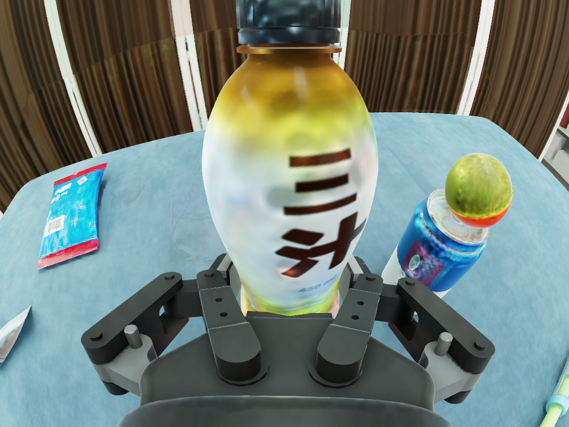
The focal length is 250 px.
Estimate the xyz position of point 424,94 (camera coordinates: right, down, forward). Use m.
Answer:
(0.553, -0.470, 0.805)

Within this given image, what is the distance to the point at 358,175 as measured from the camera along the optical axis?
0.07m

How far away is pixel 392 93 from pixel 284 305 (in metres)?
1.01

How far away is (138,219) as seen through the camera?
0.981 feet

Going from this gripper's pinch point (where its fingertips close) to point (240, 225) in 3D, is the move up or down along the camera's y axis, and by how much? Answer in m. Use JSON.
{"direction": "up", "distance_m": 0.027}

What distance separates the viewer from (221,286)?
10.0 cm

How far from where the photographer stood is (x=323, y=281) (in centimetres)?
10.0

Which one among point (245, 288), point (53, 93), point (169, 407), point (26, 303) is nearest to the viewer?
point (169, 407)

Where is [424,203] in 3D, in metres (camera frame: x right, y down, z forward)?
(0.102, -0.007, 0.163)

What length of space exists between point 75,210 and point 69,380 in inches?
9.19

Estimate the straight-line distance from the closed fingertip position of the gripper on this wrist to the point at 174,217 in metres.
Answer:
0.21

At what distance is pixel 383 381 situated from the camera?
2.04 inches

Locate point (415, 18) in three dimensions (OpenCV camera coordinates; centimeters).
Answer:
(44.6, -66.6, 58.9)

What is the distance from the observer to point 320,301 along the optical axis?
118 millimetres

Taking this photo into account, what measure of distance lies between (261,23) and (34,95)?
1067mm

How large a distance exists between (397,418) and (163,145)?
503 mm

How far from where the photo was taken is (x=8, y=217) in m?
0.31

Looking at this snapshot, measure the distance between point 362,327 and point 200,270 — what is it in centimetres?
21.4

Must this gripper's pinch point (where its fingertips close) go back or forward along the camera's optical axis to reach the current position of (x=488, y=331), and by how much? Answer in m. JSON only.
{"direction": "forward", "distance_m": 0.029}

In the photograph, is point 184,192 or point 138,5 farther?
point 138,5

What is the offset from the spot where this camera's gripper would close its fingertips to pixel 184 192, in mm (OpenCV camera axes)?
(-145, -61, 182)

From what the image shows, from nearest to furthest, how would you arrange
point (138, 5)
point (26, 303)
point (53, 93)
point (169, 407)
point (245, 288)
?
point (169, 407) < point (245, 288) < point (26, 303) < point (138, 5) < point (53, 93)

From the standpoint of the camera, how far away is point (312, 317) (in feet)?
0.28

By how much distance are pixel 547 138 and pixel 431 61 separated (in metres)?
0.73

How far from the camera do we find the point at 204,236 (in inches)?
11.03

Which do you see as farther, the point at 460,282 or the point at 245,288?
the point at 460,282

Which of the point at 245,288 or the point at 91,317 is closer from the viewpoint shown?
the point at 245,288
